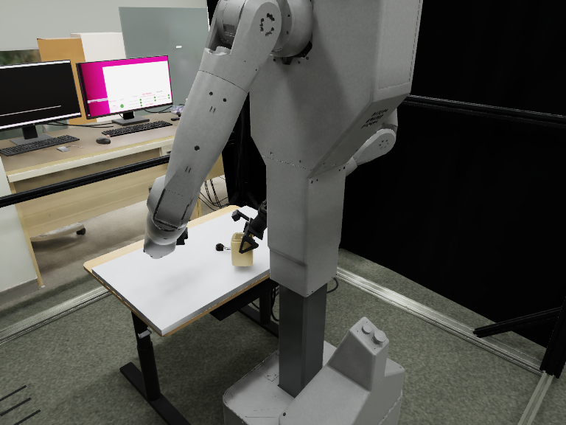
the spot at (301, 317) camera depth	1.34 metres
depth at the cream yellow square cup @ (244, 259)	1.56 metres
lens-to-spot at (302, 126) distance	1.04 metres
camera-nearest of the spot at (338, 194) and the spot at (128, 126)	the spot at (338, 194)
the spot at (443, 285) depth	2.41 metres
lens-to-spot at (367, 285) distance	2.49 metres
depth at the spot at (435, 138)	2.09 metres
